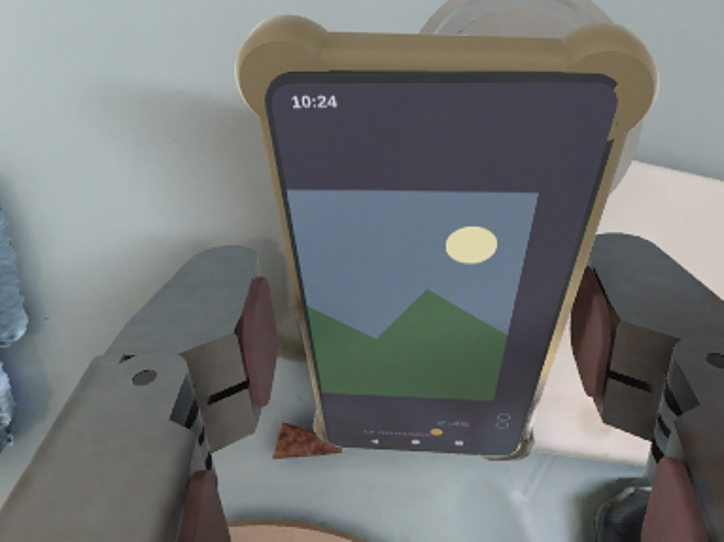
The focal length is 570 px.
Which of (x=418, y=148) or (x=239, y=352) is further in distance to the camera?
(x=239, y=352)

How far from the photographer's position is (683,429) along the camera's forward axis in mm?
102

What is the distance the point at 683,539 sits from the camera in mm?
92

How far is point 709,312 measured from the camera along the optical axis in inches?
5.18

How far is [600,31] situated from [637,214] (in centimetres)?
14.4

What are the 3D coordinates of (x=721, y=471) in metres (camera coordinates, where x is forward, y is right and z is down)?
(0.093, 0.060, 0.033)

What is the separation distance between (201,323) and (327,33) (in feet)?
0.247

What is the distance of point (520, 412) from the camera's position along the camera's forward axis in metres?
0.188

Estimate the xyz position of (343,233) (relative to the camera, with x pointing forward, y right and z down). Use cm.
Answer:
(13.8, -0.4, -1.0)

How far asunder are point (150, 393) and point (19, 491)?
0.026 metres

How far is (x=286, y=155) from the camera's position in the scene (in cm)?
12.3

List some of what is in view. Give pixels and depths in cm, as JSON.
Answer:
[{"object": "phone", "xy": [428, 195], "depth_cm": 12.6}]

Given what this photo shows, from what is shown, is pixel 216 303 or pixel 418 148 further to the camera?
pixel 216 303

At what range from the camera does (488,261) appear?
138 millimetres

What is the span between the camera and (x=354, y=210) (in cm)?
13.2

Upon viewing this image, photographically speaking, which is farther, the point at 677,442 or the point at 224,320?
the point at 224,320

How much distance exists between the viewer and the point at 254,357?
0.147 m

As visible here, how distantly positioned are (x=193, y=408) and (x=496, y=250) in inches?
3.08
